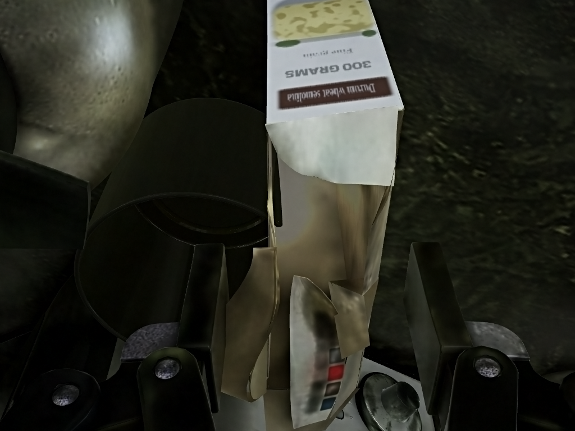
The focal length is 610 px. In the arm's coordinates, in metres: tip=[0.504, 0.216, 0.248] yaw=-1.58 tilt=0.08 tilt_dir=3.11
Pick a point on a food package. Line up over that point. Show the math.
Food package: at (320, 42)
Spot straight below the gripper: (305, 30)
Error right in the image ≈ 0.001 m
Error up in the image ≈ 0.051 m
Image right, in the arm's axes = (cos(yaw), sin(yaw)) = (cos(-1.58), sin(-1.58)) = (-0.009, -1.000)
Image up, in the arm's axes = (-sin(yaw), cos(yaw)) = (1.000, -0.009)
Move = error right * image right + error up * image up = 0.001 * (-0.009, -1.000) + 0.051 * (1.000, -0.009) = (0.051, -0.001) m
Target = tip + move = (0.504, 0.216) + (0.051, -0.001) = (0.555, 0.215) m
Length of the move = sqrt(0.051^2 + (-0.001)^2) = 0.051 m
Lined up already (within 0.02 m)? 0.051 >= 0.02, so no
